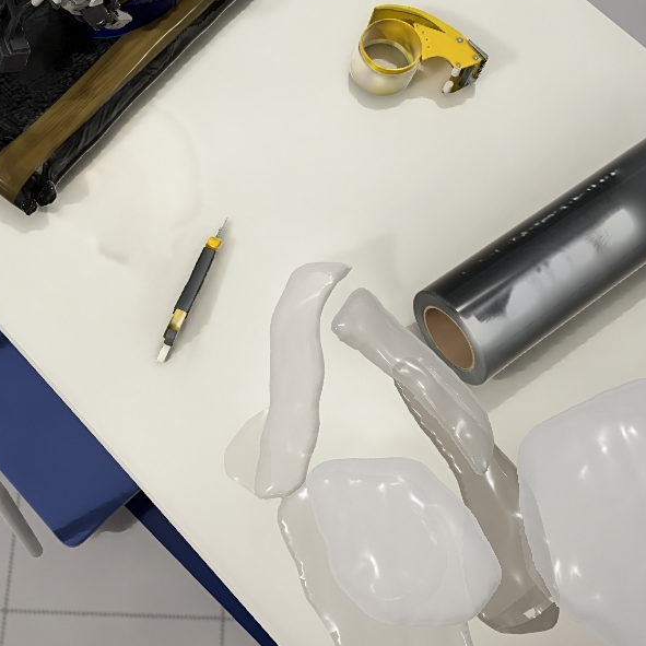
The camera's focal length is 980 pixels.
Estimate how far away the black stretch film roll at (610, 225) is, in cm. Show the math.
Physical size ≈ 11.3 cm
Edge pixels: (579, 182), (640, 267)
Size in the image = sqrt((640 - 579)^2 + (267 - 182)^2) = 105 px
Distance from the camera = focal length * physical size / size in the image = 980 * 11.3 / 105 = 105.5 cm
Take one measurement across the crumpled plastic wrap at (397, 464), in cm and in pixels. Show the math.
Physical size ≈ 24.8 cm
Edge pixels: (283, 538), (484, 409)
Size in the image = sqrt((484 - 283)^2 + (538 - 409)^2) = 239 px
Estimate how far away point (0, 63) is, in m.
1.067
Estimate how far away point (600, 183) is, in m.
1.081
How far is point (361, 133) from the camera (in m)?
1.191
